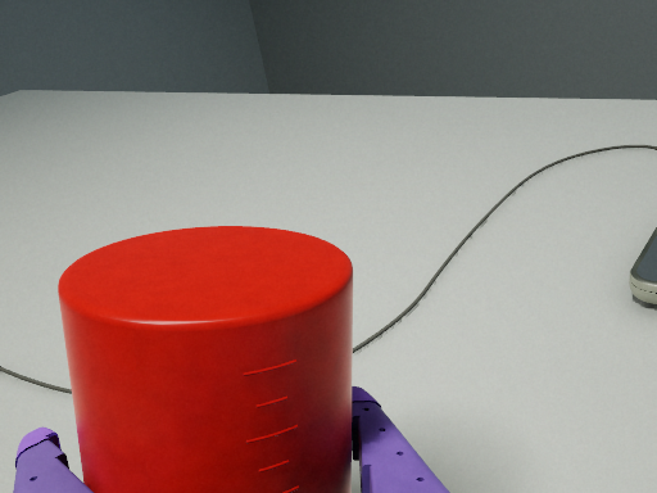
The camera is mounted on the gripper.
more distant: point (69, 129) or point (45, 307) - point (69, 129)
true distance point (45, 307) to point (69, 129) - 533 mm
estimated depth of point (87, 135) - 843 mm
